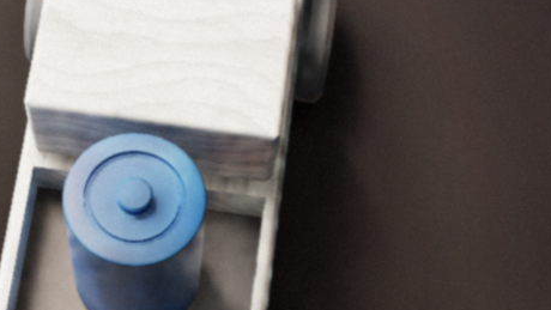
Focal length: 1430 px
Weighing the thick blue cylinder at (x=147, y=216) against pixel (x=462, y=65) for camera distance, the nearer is the thick blue cylinder at (x=147, y=216).
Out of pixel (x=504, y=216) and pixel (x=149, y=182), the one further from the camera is pixel (x=504, y=216).
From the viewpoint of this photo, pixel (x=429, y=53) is forty-five centimetres away.
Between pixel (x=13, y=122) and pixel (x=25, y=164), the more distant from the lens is pixel (x=13, y=122).
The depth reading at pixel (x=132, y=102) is thirty-five centimetres.
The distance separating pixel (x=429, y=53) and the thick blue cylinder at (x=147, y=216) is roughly sixteen centimetres.
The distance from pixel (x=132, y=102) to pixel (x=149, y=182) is three centimetres.
